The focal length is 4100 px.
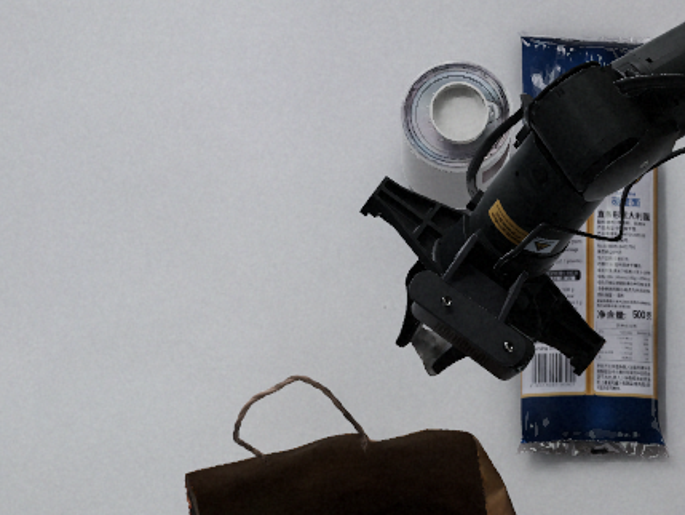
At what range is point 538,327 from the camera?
2376 mm

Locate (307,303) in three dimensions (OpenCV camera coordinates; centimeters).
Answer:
(-2.4, 3.1, 277.1)

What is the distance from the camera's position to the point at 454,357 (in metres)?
2.459

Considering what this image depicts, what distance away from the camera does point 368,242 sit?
2780mm

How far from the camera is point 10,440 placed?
275.2cm

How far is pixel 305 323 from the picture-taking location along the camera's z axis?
2768mm

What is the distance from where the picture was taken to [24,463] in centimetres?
274.9

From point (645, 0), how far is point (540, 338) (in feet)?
1.537

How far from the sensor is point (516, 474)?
2.743 m

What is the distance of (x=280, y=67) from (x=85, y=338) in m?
0.230

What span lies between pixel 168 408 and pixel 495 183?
1.525 ft

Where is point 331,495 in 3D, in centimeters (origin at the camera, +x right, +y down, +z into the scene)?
(-0.7, 15.4, 266.5)

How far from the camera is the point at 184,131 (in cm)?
279.9

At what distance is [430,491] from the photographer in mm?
2668

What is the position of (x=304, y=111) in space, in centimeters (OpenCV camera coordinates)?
(-2.6, -10.0, 280.1)
